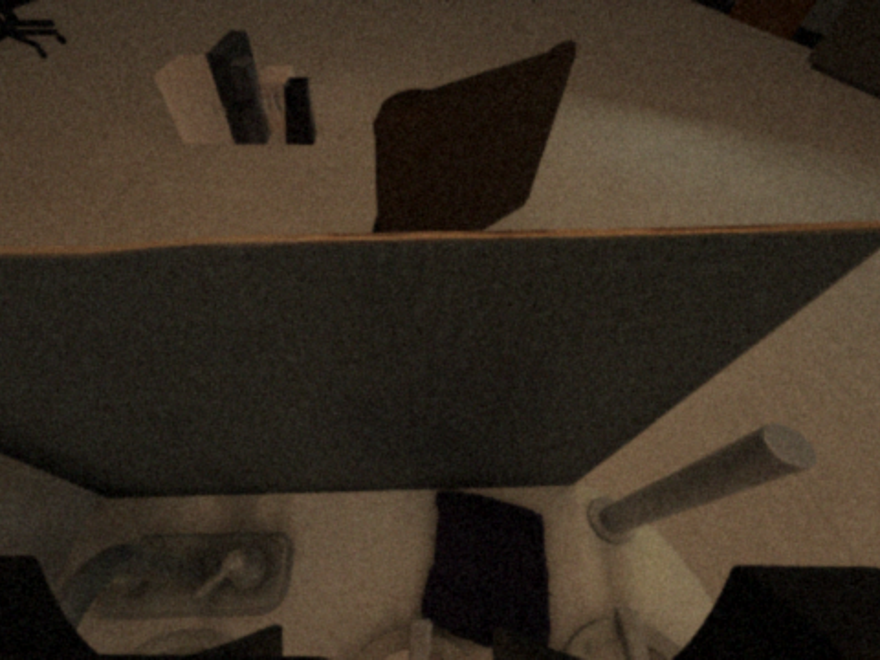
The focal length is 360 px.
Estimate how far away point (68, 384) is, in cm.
19.9
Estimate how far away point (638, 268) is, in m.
0.143
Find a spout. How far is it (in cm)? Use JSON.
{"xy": [85, 582], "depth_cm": 19.1}
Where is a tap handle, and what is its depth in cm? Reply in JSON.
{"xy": [252, 560], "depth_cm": 29.4}
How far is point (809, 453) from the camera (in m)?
0.190
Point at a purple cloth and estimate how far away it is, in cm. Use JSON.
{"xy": [497, 583], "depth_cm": 31.4}
